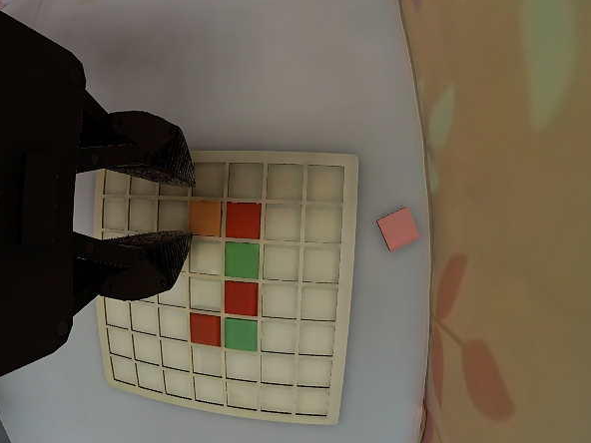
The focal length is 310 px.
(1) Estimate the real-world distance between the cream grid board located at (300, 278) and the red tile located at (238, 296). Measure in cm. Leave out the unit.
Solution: 4.9
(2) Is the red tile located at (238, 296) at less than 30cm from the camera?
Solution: Yes.
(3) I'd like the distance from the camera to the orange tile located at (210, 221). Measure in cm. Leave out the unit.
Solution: 22.5
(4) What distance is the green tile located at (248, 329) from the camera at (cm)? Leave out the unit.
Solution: 22.4
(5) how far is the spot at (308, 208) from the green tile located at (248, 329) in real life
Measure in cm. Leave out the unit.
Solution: 10.2
